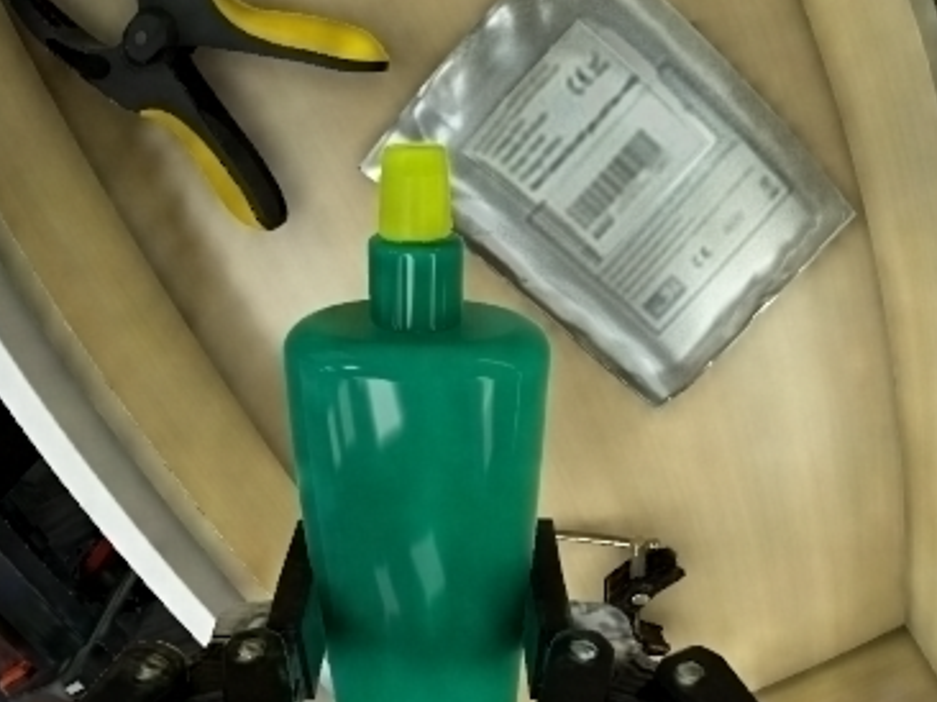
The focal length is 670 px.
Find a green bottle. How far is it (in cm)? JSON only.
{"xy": [418, 365], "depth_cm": 10.1}
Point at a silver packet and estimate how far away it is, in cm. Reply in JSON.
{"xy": [582, 80], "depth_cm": 24.0}
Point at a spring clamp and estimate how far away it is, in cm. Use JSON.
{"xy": [136, 73], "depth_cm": 22.2}
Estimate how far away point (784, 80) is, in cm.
24.4
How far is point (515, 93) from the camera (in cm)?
24.3
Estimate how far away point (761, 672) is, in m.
0.431
